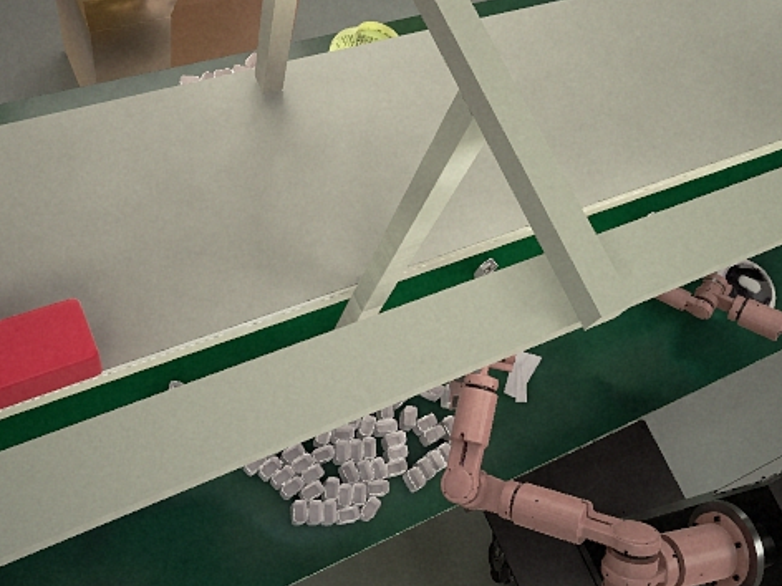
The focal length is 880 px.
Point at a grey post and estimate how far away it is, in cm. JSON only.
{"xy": [419, 199], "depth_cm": 114.1}
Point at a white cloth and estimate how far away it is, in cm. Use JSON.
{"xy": [519, 369], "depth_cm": 202.4}
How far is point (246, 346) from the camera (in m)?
1.878
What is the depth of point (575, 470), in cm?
242.9
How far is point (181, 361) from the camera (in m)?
1.829
